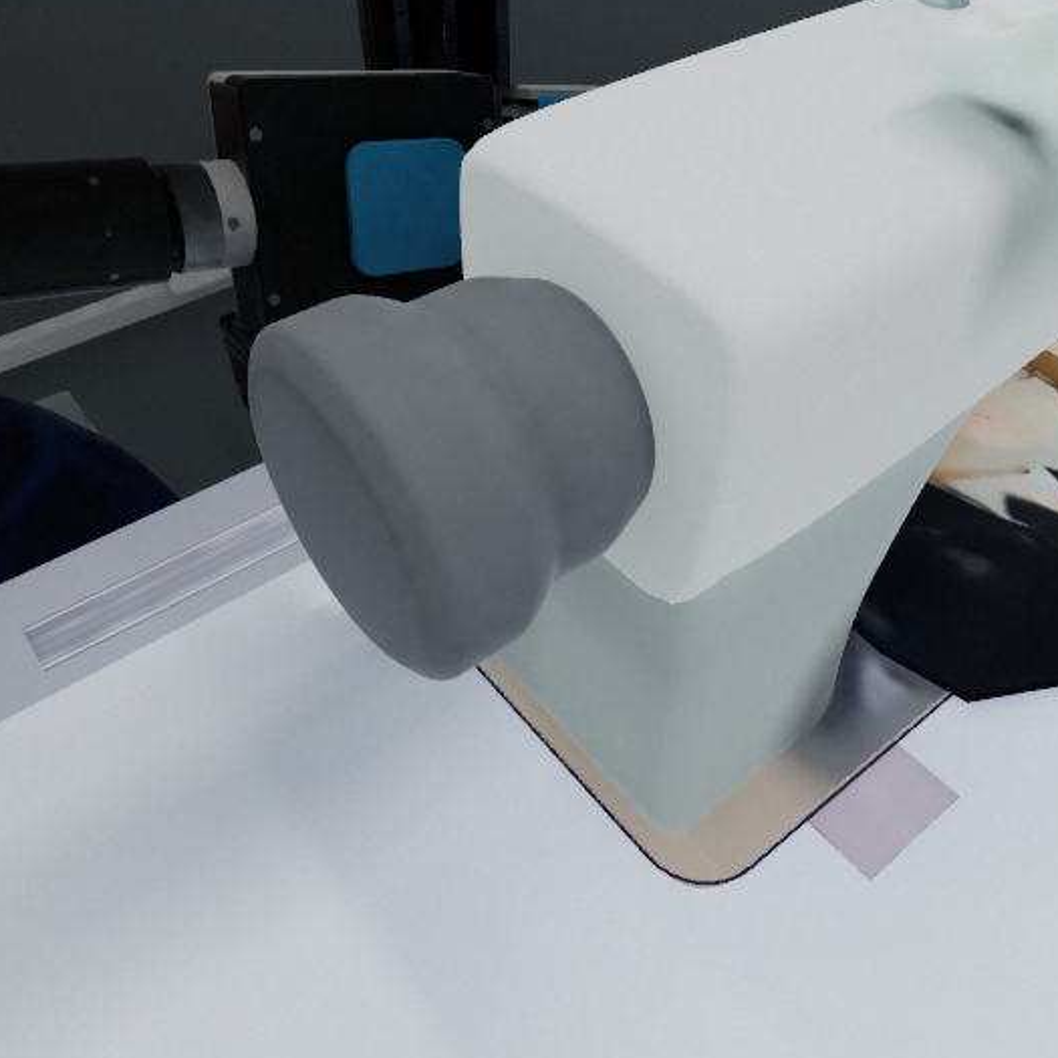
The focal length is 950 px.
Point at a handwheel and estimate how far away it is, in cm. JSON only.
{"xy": [454, 432], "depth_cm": 18.8}
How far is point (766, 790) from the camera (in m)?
0.35
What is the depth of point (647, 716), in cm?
31.2
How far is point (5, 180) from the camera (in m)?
0.32
